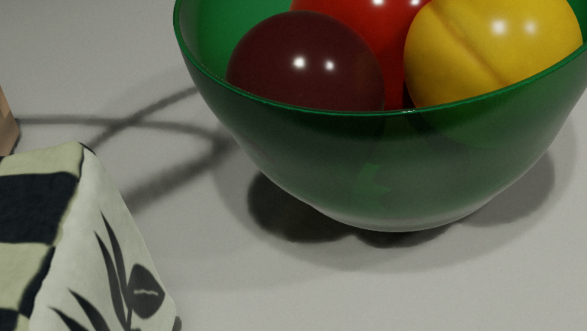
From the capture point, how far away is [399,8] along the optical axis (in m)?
0.281

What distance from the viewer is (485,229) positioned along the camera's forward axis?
0.973ft

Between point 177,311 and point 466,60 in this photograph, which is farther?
point 177,311

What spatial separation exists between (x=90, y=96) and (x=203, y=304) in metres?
0.155

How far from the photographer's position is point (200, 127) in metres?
0.367

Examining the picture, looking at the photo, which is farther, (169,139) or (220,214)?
(169,139)

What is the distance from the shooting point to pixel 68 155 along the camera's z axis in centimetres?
22.3

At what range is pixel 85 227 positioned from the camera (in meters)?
0.207

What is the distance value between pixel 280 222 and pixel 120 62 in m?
0.155

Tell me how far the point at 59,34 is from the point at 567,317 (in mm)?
316

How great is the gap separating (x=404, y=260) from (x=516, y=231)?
4.4 centimetres

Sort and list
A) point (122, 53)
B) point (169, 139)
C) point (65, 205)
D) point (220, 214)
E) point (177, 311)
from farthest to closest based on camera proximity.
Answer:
point (122, 53) > point (169, 139) > point (220, 214) > point (177, 311) > point (65, 205)

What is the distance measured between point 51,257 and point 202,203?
0.132 metres

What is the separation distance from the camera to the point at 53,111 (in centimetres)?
39.1

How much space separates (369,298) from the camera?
0.279 m

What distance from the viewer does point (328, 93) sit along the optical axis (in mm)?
247

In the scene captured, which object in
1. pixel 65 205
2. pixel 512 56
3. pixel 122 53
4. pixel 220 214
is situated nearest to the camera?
pixel 65 205

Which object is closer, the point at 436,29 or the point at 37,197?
the point at 37,197

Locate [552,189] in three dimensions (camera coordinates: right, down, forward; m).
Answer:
(0.101, 0.009, 0.308)

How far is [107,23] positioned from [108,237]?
10.27 inches

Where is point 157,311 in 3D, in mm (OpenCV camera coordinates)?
(-43, 46, 253)

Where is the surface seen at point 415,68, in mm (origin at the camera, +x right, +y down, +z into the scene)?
(40, -31, 257)

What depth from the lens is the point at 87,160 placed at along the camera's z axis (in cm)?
22.5
